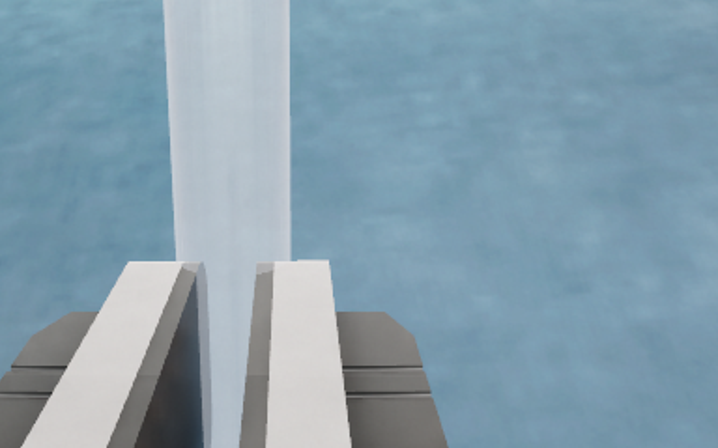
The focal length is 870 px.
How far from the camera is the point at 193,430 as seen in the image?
2.95 inches

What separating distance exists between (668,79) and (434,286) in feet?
0.457

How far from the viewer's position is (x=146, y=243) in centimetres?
26.8

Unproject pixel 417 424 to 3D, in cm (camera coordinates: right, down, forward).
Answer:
(0.4, 1.4, 6.1)

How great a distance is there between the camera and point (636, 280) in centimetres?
26.6

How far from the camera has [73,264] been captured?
0.261m

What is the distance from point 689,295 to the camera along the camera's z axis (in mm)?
263

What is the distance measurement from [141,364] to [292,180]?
0.231 m

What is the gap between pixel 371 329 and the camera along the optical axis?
0.075 meters

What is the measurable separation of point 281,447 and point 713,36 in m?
0.348

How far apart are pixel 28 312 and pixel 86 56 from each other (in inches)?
4.87

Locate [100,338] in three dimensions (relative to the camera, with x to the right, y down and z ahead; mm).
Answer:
(-19, 9, 63)

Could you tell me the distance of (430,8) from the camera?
1.185 ft

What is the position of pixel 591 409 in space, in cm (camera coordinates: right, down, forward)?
(6.1, 4.9, 23.5)

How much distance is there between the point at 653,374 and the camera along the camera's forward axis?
244 millimetres

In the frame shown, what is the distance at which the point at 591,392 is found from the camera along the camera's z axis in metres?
0.239

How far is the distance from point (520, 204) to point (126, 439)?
0.804 ft
